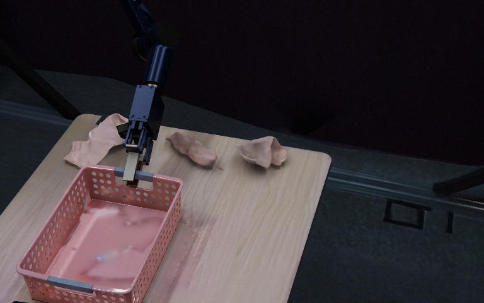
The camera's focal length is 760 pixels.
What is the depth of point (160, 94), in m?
1.541
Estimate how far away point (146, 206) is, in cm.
150.4
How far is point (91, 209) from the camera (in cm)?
150.5
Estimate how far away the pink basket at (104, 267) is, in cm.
139.3
